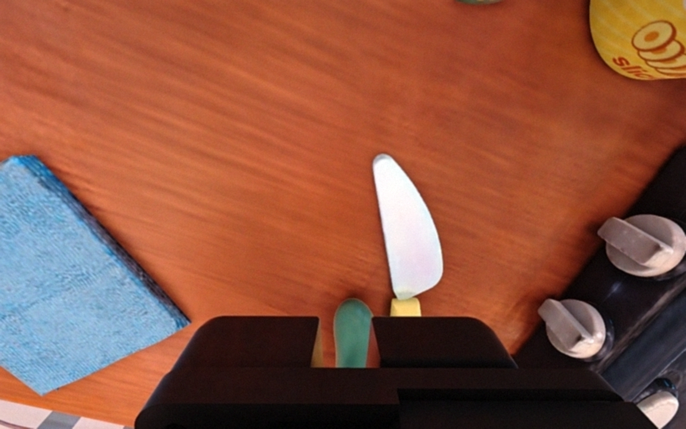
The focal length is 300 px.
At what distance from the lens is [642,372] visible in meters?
0.125

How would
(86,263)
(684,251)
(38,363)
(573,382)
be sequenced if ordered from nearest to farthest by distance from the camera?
(573,382) → (684,251) → (86,263) → (38,363)

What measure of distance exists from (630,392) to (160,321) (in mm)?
222

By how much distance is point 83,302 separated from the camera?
0.488 ft

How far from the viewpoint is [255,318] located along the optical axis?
49 millimetres

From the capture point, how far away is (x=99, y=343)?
0.158 metres

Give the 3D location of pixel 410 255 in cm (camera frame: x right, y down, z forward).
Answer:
(3.3, 2.0, 14.7)

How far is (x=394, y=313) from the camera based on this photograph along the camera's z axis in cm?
15.4

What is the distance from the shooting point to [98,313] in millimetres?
151

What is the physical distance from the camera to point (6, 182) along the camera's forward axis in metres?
0.126

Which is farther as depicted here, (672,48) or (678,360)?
(678,360)

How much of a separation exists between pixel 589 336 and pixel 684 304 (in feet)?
0.114

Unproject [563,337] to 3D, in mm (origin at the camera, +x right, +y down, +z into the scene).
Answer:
(102, 57, 138)

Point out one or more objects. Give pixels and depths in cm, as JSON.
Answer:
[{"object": "toy knife", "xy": [411, 222], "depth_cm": 14.1}]

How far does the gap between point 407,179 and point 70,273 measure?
167mm

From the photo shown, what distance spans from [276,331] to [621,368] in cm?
16.4

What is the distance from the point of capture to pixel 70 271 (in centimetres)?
14.2

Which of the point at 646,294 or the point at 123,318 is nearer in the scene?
the point at 646,294
